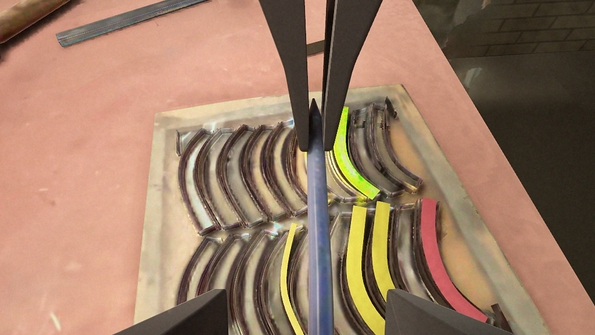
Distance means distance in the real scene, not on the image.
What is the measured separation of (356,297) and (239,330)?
6.8 cm

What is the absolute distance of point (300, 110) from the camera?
11.0cm

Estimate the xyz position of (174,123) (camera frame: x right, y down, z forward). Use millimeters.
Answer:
(-106, -38, 259)

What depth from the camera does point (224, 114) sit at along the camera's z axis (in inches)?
10.40

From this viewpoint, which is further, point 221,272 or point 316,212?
point 221,272

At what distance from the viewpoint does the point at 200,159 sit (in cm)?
22.9

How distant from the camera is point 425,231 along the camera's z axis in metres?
0.19

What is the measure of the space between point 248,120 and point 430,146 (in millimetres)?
152

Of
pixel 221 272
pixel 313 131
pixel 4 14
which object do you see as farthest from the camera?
pixel 4 14

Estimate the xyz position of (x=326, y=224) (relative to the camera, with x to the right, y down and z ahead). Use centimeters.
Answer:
(1.0, 1.9, 10.3)

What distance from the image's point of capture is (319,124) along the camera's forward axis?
129 mm

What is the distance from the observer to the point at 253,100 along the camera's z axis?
274mm

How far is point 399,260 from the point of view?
0.19m

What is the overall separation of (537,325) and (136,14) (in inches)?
18.82

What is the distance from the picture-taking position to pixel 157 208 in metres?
0.21

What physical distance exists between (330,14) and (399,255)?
0.474 ft

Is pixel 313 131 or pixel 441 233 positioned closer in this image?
pixel 313 131
